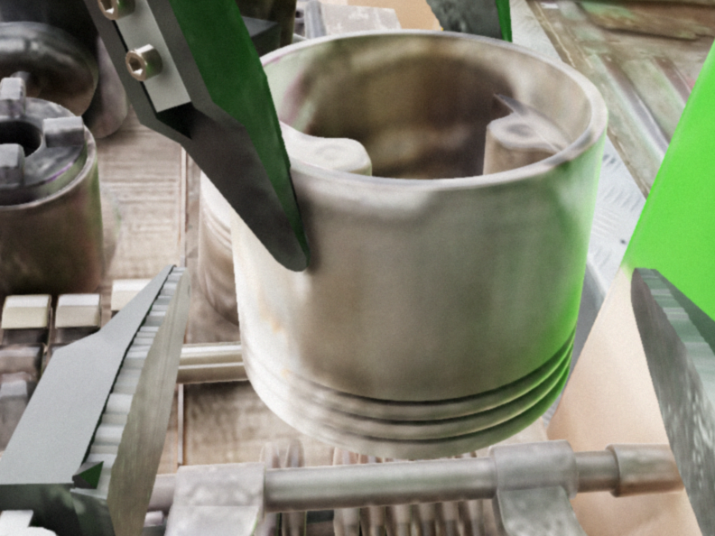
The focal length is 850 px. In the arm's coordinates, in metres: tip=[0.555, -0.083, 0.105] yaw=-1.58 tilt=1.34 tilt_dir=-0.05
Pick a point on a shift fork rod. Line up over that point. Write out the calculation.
Shift fork rod: pixel (538, 489)
Where the gripper would land: (390, 331)
Error right in the image ≈ 0.068 m
Error up in the image ≈ 0.021 m, ignoring height (the point only appears below the landing spot because of the viewpoint)
Image right, in the arm's axes = (cos(yaw), sin(yaw)) = (cos(-1.58), sin(-1.58)) = (-0.009, -1.000)
Image up, in the arm's axes = (-sin(yaw), cos(yaw)) = (1.000, -0.009)
Move = error right × image right + error up × image up = 0.068 × (-0.009, -1.000) + 0.021 × (1.000, -0.009) = (0.020, -0.068) m
New position = tip + move = (0.555, -0.083) + (0.020, -0.068) = (0.575, -0.151) m
Distance to move = √(0.020² + (-0.068)²) = 0.071 m
Lined up to begin with (within 0.02 m)? 0.071 ≥ 0.02, so no
